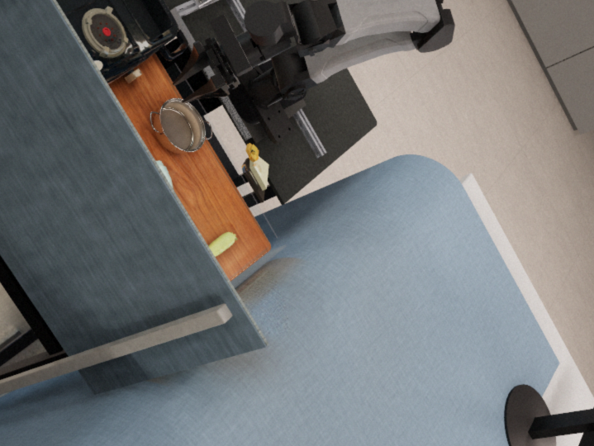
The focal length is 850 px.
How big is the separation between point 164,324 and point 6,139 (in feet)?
1.093

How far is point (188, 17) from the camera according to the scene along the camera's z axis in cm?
167.5

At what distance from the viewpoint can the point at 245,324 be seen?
1093mm

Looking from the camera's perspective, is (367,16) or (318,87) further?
(318,87)

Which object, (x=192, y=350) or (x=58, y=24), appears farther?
(x=192, y=350)

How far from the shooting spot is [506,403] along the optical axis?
5.946 ft

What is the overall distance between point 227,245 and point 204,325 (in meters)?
0.405

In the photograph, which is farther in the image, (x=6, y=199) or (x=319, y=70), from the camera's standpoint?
(x=319, y=70)

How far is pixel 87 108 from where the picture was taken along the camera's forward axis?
3.474 feet

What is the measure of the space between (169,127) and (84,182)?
391mm

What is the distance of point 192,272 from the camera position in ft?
3.607

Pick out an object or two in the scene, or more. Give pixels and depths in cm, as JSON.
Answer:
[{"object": "silver pot", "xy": [182, 119], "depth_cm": 152.5}, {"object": "green-handled utensil", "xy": [228, 239], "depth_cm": 150.2}]

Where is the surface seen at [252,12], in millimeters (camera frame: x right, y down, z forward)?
(-68, -320, 1301)

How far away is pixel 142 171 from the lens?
1.060 m

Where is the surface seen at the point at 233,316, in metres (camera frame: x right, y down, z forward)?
(-0.082, 0.121, 1.098)

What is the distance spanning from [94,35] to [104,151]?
0.374 metres

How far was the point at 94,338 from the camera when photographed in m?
1.280

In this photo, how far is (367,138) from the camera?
313.3cm
